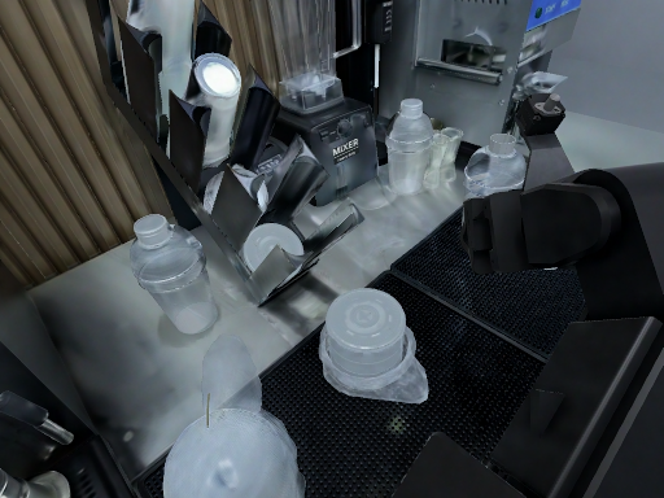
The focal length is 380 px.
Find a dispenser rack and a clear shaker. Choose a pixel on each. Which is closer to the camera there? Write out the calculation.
Dispenser rack: pixel (298, 169), depth ≈ 50.3 cm
Clear shaker: pixel (409, 156), depth ≈ 76.8 cm
Comparison: 50.3 < 76.8
Closer to the camera: dispenser rack
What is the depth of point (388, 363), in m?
0.46
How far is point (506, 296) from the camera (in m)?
0.60
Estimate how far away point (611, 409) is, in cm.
17.4
